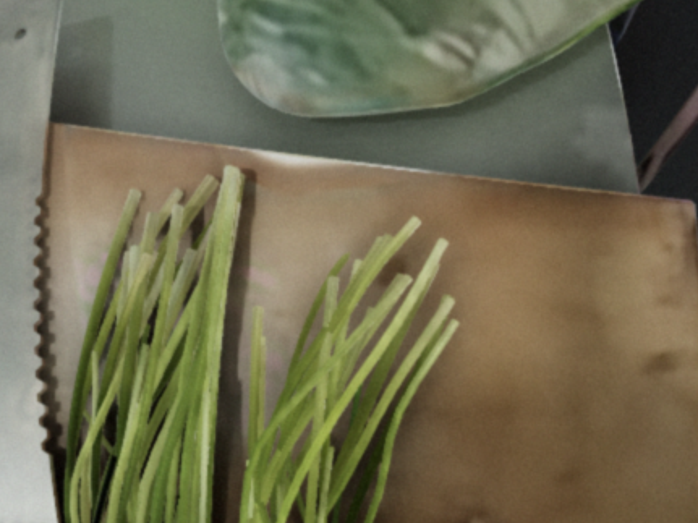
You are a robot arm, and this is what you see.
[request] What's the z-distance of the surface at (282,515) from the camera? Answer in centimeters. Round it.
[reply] around 14 cm
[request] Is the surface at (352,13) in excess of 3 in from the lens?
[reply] yes
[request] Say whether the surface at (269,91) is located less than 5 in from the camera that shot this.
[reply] no
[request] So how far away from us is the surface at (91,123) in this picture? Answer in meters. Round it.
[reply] around 0.22 m
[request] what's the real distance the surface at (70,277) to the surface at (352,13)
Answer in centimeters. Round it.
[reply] around 12 cm
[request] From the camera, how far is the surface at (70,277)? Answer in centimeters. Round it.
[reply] around 17 cm
